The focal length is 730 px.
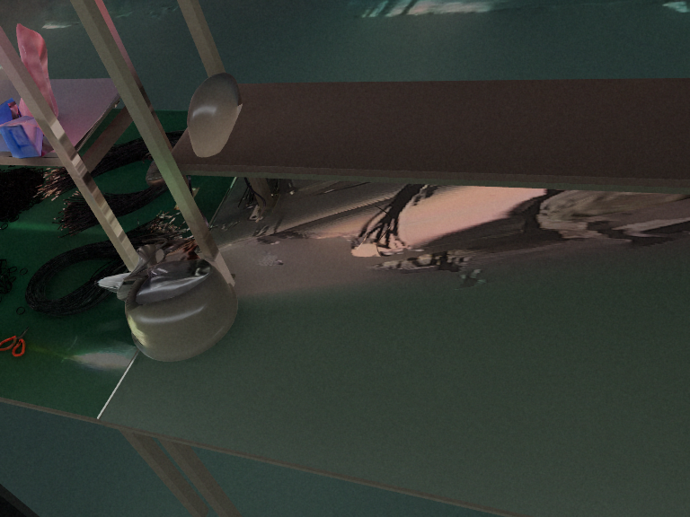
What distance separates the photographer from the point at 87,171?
184.0 cm

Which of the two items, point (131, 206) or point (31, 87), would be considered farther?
point (131, 206)

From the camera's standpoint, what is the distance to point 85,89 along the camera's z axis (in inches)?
79.46

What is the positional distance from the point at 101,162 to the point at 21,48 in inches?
34.85

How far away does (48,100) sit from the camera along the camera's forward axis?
1.704 m

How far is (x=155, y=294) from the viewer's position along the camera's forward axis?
1816 mm

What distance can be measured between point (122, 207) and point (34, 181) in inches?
16.58

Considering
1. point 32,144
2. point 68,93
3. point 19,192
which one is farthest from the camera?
point 19,192

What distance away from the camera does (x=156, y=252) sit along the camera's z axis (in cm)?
200.8

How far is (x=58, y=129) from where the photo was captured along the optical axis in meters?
1.736

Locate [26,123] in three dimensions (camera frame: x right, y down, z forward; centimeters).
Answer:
(-76.7, -32.6, 176.9)

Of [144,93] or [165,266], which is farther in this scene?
[144,93]

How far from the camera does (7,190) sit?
2479 mm

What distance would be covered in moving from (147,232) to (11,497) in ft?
2.952

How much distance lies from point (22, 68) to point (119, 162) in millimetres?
889

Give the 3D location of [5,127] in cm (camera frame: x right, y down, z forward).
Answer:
(-82.2, -31.9, 177.9)

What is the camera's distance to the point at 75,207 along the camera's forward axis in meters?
2.376
